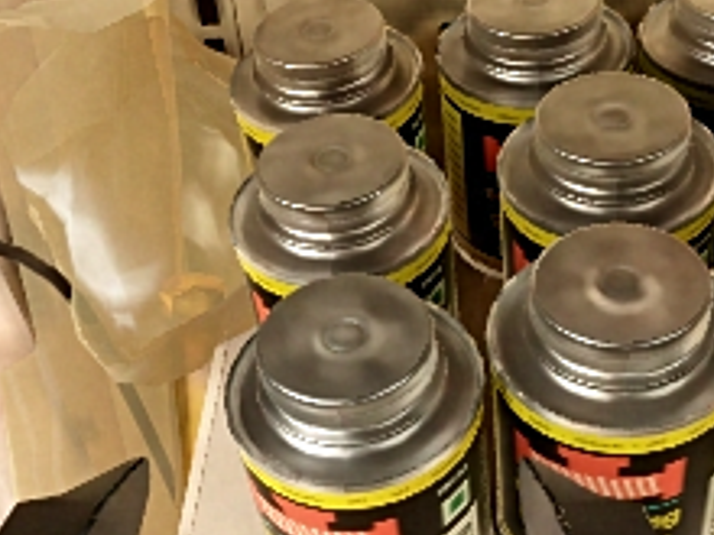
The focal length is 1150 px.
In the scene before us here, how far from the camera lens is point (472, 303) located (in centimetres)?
42.0

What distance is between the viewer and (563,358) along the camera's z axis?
281 millimetres

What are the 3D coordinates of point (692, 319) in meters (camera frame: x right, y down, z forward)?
(0.079, 0.012, 0.271)

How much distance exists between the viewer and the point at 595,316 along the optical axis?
27.5cm

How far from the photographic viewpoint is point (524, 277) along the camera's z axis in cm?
31.4

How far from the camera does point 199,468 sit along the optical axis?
0.380 metres

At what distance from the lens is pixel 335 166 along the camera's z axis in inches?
12.97

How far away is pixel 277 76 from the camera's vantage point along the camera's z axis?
1.239 feet

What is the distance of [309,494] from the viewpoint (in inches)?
10.82

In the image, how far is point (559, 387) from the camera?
0.283 metres
